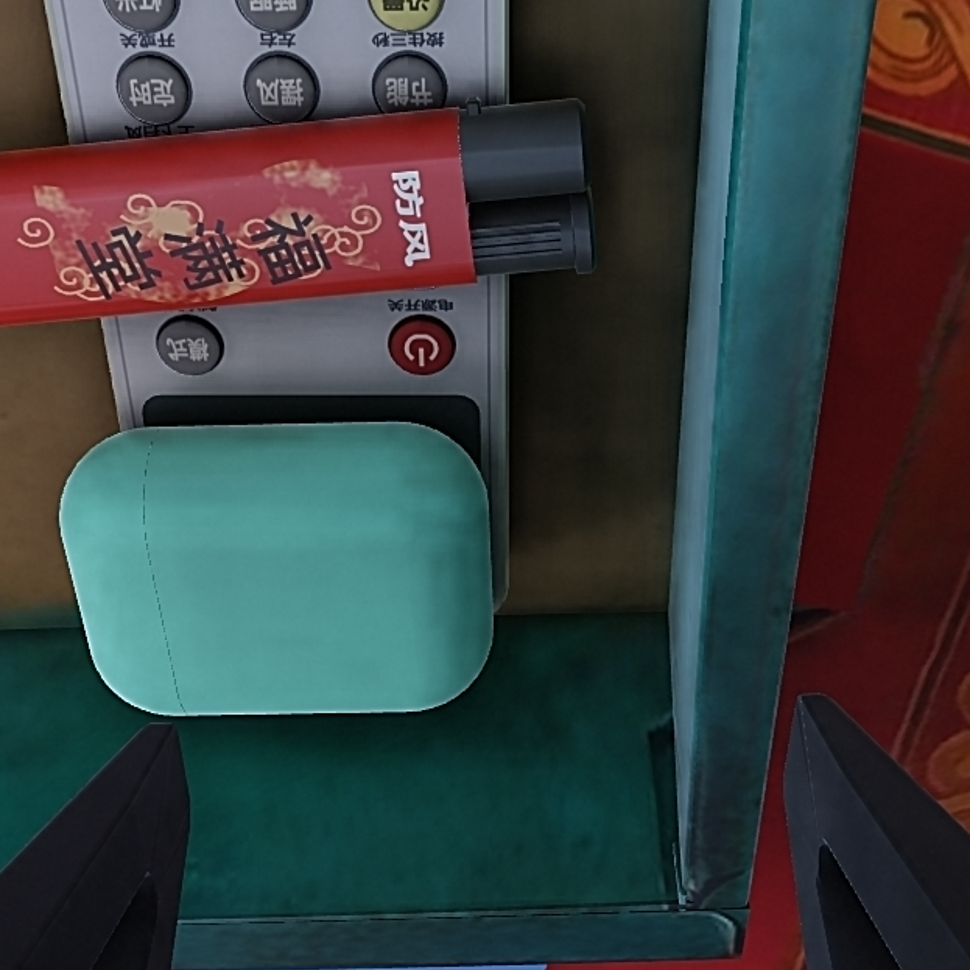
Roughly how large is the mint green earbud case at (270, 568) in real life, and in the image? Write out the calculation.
Physical span ~ 5.4 cm
Opposite edges: (71, 573), (490, 564)
Apparent span = sqrt((490 - 71)**2 + (573 - 564)**2) = 419 px
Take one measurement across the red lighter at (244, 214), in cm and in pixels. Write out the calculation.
Physical span ~ 2.1 cm
Opposite edges: (237, 129), (253, 303)
Apparent span = sqrt((253 - 237)**2 + (303 - 129)**2) = 175 px
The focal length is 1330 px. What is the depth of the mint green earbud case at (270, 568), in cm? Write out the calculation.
Distance = focal length * physical span / apparent span = 1330 * 5.4 / 419 = 17.1 cm
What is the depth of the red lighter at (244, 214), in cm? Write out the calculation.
Distance = focal length * physical span / apparent span = 1330 * 2.1 / 175 = 16.0 cm
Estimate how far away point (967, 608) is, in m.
0.219
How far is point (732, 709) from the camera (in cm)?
15.9
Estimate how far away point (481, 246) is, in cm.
15.6
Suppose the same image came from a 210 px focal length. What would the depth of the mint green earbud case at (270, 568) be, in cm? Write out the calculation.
Distance = focal length * physical span / apparent span = 210 * 5.4 / 419 = 2.7 cm
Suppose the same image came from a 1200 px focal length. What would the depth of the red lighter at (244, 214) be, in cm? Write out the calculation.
Distance = focal length * physical span / apparent span = 1200 * 2.1 / 175 = 14.4 cm
